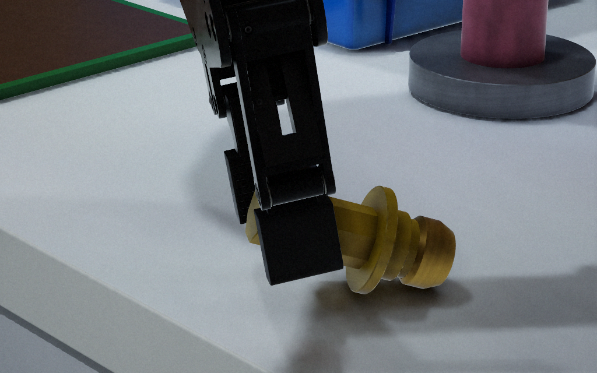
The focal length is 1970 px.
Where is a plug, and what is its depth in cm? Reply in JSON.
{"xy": [394, 251], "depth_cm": 49.6}
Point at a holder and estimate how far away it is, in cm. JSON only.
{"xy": [497, 69], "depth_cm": 64.3}
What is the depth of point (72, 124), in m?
0.623
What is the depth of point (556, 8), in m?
0.755
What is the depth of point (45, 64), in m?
0.665
